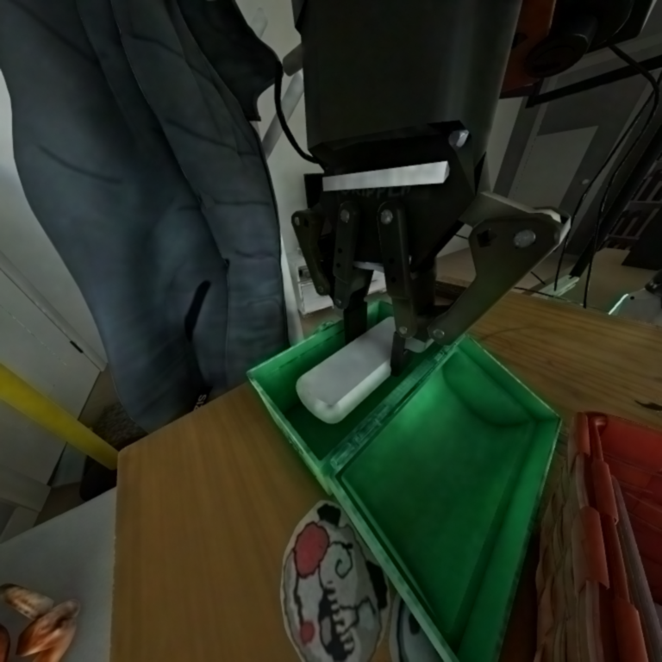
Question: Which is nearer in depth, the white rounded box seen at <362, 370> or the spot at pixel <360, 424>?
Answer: The spot at pixel <360, 424> is closer to the camera.

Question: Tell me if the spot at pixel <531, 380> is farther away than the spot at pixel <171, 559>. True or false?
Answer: True.

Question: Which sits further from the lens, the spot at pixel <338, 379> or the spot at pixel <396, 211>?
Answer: Looks like the spot at pixel <338, 379>.

